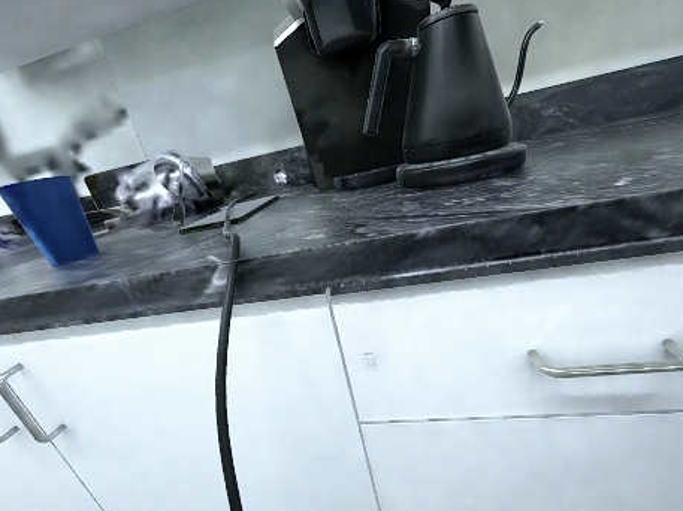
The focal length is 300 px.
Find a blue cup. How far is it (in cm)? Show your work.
Location: (59, 215)
Edge pixels: (31, 179), (65, 264)
Size in the image = √((65 − 31)² + (264 − 179)²) = 92 px
Real size ≈ 11.6 cm
Distance = focal length × real size ÷ size in the image = 300 × 11.6 ÷ 92 = 37.8 cm
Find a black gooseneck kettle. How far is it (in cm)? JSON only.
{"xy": [470, 85], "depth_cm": 36.8}
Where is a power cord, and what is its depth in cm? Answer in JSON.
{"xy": [223, 345], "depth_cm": 23.4}
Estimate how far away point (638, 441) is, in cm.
29.5
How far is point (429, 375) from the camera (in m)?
0.299
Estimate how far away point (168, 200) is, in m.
0.649
